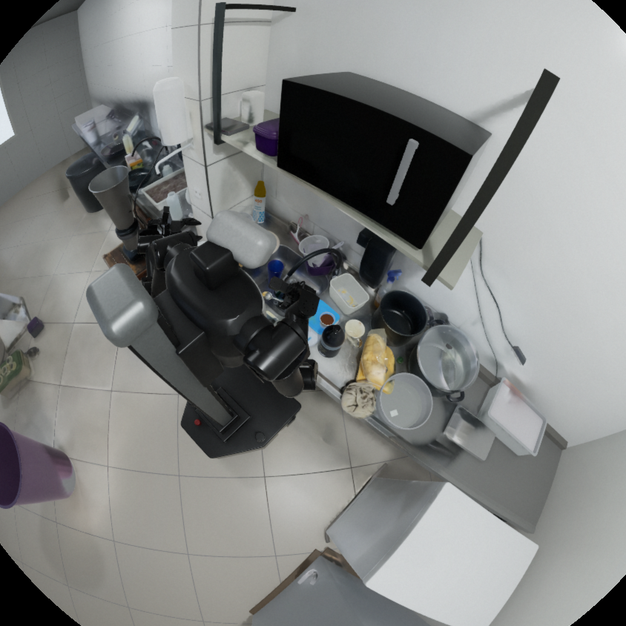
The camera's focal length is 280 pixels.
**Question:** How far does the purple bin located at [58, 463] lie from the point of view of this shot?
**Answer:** 111.0cm

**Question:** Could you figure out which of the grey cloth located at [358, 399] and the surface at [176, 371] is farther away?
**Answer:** the grey cloth located at [358, 399]

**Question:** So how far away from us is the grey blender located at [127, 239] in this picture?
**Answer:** 159.3cm

